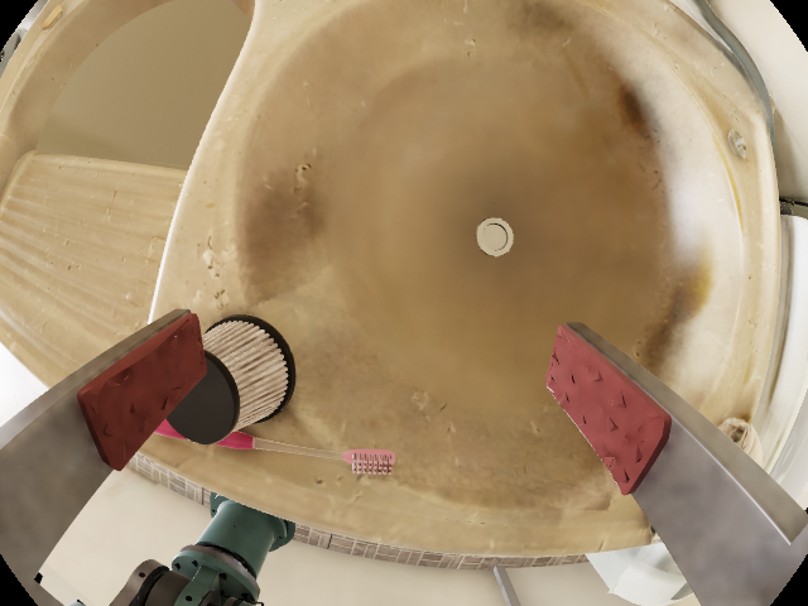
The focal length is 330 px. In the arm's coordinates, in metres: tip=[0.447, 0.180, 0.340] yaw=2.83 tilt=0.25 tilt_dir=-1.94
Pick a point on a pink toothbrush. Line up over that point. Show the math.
Pink toothbrush: pixel (356, 455)
Spot straight below the gripper: (383, 300)
Error right in the image ≈ -0.014 m
Error up in the image ≈ -0.091 m
Image right, in the arm's axes = (cos(yaw), sin(yaw)) = (cos(2.83), sin(2.83)) = (-0.952, 0.307)
Image up, in the arm's axes = (-sin(yaw), cos(yaw)) = (-0.307, -0.952)
Move = error right × image right + error up × image up = -0.014 × (-0.952, 0.307) + (-0.091) × (-0.307, -0.952) = (0.041, 0.082) m
Target = tip + move = (0.447, 0.180) + (0.041, 0.082) = (0.488, 0.262) m
Length of the move = √(0.041² + 0.082²) = 0.092 m
Lined up before the move (within 0.02 m)? 0.092 ≥ 0.02, so no
